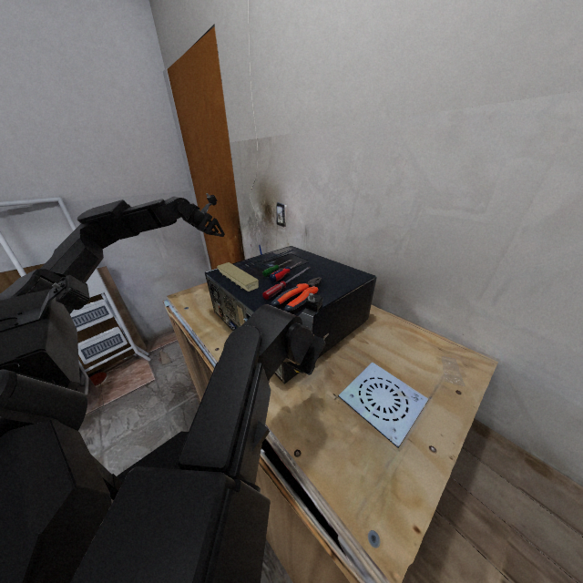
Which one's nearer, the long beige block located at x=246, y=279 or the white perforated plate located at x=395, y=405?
The white perforated plate.
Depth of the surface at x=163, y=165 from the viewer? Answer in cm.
About 169.3 centimetres.
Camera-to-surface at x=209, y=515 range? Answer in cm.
About 12.8 centimetres.
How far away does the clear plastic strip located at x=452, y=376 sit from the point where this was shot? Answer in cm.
About 57.6 centimetres.
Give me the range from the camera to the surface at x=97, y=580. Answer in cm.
About 11.8 centimetres.
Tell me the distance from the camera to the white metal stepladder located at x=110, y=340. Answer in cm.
About 166.2 centimetres.
